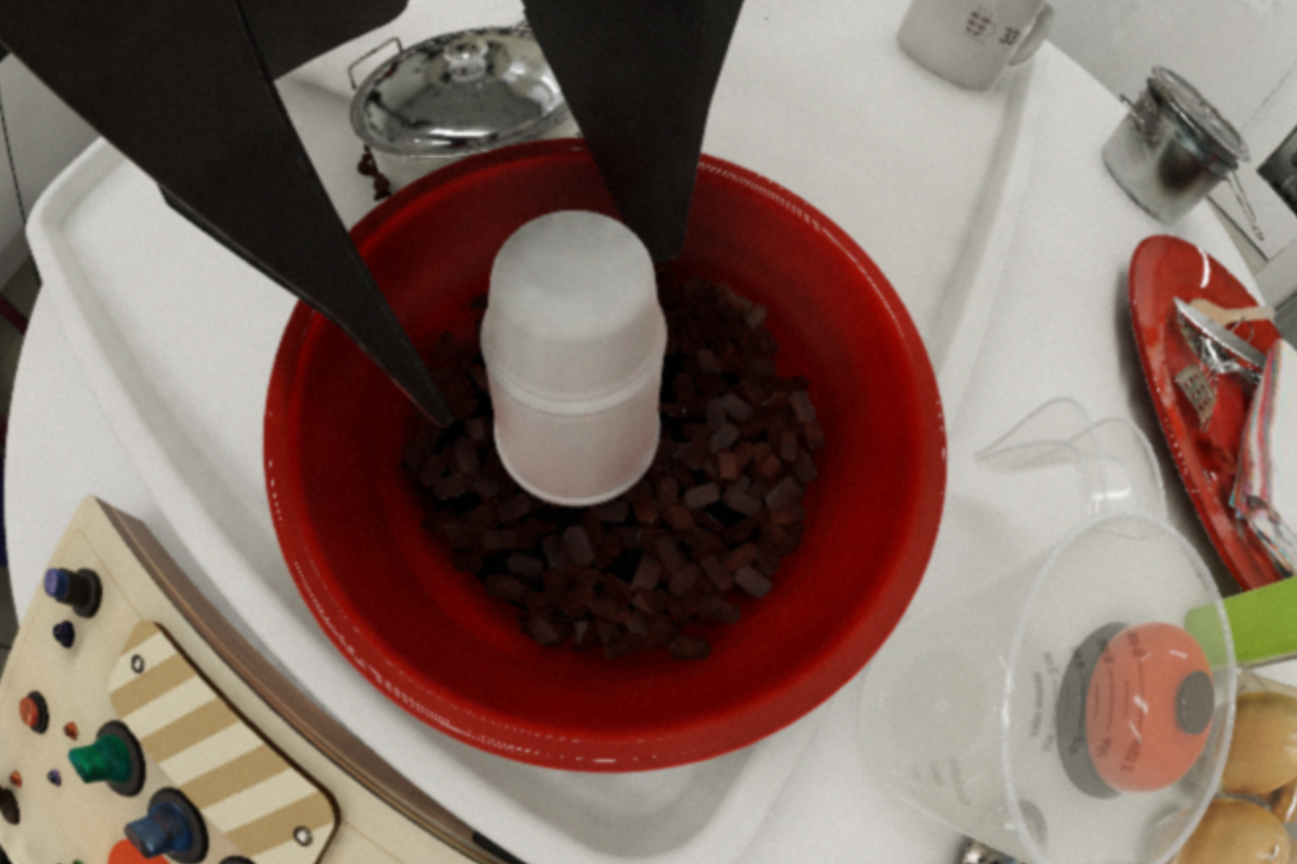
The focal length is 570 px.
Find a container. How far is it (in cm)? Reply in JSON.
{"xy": [561, 359], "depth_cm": 9.2}
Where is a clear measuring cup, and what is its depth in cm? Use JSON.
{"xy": [1053, 699], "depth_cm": 14.3}
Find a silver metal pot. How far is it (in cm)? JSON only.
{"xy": [1187, 123], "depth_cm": 23.6}
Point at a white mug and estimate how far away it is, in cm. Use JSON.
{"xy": [943, 34], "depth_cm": 29.0}
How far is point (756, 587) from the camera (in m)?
0.140
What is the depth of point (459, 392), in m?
0.153
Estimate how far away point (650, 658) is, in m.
0.135
